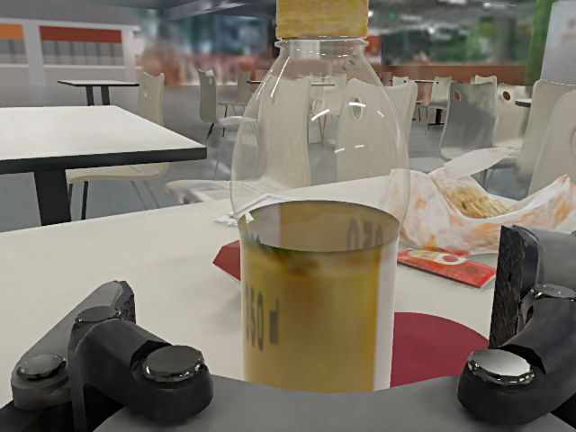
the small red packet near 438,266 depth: 0.384 metres
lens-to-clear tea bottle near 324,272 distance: 0.146 metres
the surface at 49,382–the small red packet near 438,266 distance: 0.343 metres
